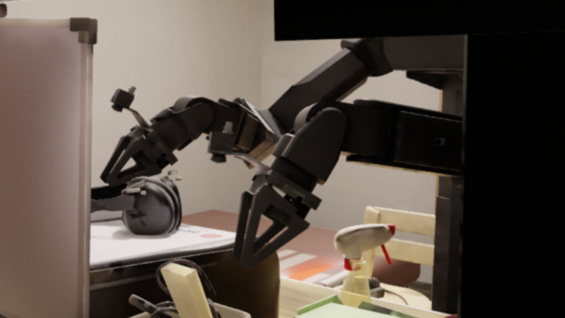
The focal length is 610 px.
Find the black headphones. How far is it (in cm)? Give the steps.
Location: (148, 200)
Edges: (131, 180), (143, 235)
Apparent size = √((143 − 131)² + (235 − 180)²) = 56 px
Real size ≈ 8.2 cm
Depth = focal length × real size ÷ apparent size = 610 × 8.2 ÷ 56 = 89.3 cm
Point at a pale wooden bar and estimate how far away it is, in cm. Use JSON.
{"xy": [183, 285], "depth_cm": 51.5}
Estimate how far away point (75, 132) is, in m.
0.564
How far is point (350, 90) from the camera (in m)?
1.383
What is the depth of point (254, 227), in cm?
64.9
